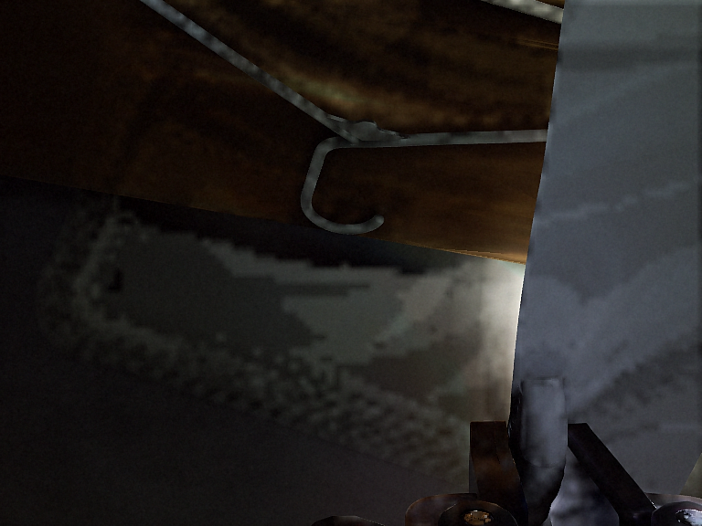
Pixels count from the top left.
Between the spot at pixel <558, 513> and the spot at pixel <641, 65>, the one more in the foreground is the spot at pixel <641, 65>.
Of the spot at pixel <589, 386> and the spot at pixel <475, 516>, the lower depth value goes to the spot at pixel <475, 516>.
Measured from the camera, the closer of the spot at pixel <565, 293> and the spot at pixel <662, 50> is the spot at pixel <662, 50>.
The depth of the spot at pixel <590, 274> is 0.130 metres.
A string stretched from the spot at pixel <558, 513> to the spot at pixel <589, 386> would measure 0.026 metres.
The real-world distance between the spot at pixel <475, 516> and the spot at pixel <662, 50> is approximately 0.068 metres.
